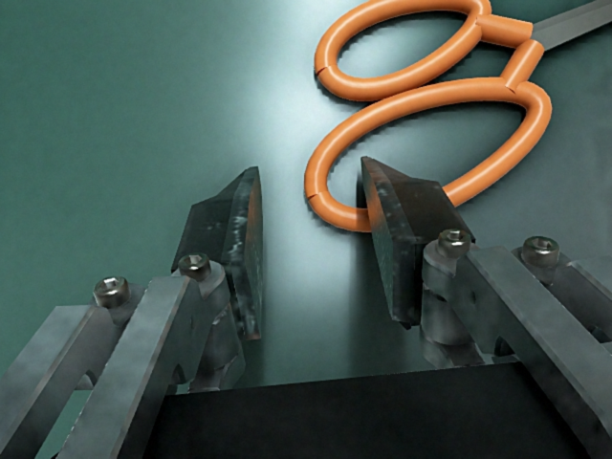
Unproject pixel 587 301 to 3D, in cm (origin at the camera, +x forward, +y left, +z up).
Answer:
(6.1, -3.7, -0.9)

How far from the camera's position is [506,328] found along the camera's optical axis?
5.8cm

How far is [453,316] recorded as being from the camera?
8.0 centimetres

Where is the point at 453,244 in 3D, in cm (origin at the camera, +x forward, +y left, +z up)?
(7.6, -2.4, -0.2)

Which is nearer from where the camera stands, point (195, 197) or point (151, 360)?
point (151, 360)

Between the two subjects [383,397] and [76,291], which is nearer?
[383,397]

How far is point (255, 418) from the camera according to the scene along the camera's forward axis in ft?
0.176

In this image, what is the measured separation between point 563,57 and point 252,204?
4.48 inches

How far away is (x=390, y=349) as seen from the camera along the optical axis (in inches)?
5.64

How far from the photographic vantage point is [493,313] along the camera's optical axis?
0.061 meters

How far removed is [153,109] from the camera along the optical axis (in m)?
0.150

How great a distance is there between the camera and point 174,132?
14.9cm

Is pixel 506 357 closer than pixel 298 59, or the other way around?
pixel 506 357

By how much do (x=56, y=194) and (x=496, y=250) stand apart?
0.441ft

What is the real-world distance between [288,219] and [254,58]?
5.3 centimetres

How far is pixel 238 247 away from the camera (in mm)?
89

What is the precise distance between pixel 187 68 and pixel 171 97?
0.42 inches
